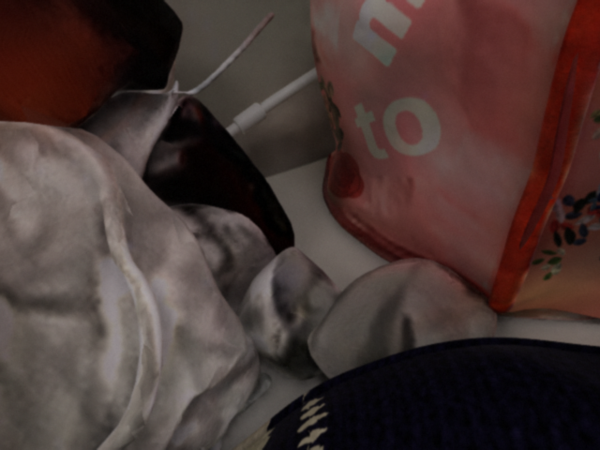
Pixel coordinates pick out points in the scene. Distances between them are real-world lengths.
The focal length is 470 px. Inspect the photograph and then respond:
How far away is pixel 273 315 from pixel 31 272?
0.107 meters

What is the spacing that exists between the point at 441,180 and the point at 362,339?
0.086 meters

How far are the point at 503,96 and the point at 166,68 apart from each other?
0.159 m

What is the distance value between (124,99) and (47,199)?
0.316ft

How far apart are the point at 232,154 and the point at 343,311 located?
11.7 centimetres

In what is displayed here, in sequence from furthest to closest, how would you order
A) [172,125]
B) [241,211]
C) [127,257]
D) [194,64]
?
[194,64], [241,211], [172,125], [127,257]

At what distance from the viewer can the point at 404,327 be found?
0.199 metres

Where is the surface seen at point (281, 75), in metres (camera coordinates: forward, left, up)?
(0.391, 0.015, 0.124)

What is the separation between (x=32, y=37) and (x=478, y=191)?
0.192 m

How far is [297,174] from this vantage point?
0.416 metres

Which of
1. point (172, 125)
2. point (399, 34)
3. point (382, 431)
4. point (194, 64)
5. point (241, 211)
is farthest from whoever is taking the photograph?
point (194, 64)

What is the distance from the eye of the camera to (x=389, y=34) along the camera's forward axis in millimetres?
203

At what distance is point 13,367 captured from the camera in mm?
128

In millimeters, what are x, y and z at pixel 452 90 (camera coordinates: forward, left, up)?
(194, -62, 55)

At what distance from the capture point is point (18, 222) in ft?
0.455

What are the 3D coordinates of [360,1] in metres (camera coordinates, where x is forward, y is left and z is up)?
(0.210, -0.027, 0.099)

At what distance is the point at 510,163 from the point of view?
0.178m

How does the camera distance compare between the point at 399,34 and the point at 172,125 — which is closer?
the point at 399,34

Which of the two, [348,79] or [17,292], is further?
[348,79]

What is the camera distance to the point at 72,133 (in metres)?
0.159

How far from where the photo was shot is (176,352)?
163 millimetres

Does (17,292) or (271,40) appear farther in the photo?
(271,40)

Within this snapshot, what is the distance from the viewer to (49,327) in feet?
0.456
